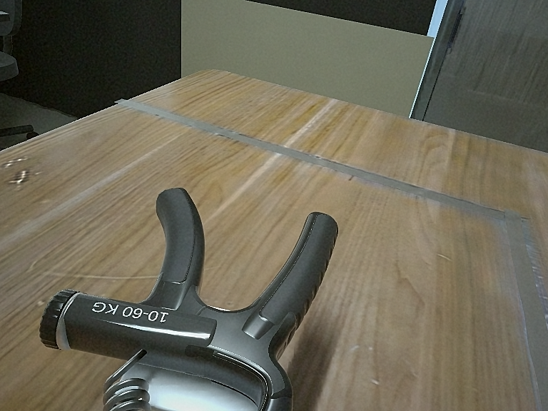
From where the camera is, is the black grip strengthener at column 256, row 335 the more distant one compared to pixel column 452, row 227?
Answer:
no
From where the camera is, is pixel column 434, row 321 the more distant one compared to pixel column 192, row 185?
Answer:
no
From where the camera is, is pixel column 75, row 232 the more distant one compared to pixel column 370, row 84?
Answer:
no
From where the camera is, is pixel column 370, row 233 the more distant one compared to pixel column 298, row 44?
Answer:
no
